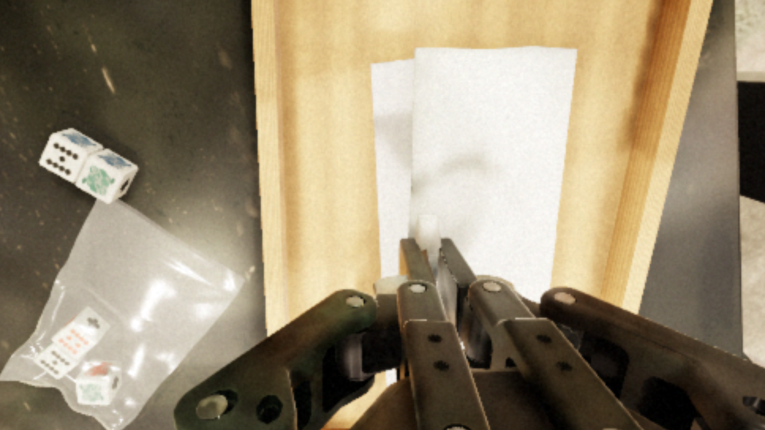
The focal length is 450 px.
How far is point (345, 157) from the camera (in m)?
0.20
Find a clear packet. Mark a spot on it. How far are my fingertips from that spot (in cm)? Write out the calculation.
Where the fingertips would meet: pixel (425, 261), depth ≈ 17.4 cm
Clear packet: pixel (135, 283), depth ≈ 21.0 cm
Ahead = object depth − fingertip depth = 21.0 − 17.4 = 3.6 cm
Right of the fingertips ≈ -12.8 cm
Down from the fingertips ≈ 1.5 cm
Straight-line distance = √(ahead² + right² + down²) = √(3.6² + (-12.8)² + 1.5²) = 13.4 cm
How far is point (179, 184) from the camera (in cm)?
21.0
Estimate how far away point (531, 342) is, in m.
0.10
